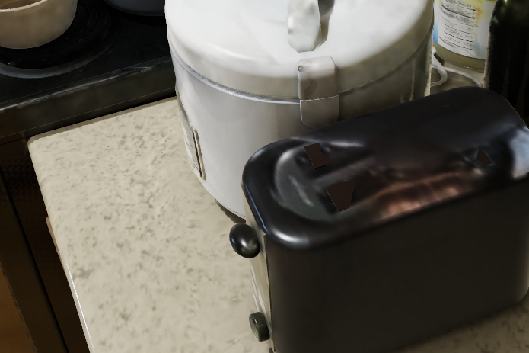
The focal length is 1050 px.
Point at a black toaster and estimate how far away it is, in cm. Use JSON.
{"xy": [417, 179], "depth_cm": 89.5}
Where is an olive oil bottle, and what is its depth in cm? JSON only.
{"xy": [528, 14], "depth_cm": 104.1}
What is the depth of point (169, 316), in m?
1.065
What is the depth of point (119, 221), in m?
1.161
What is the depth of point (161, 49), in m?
1.299
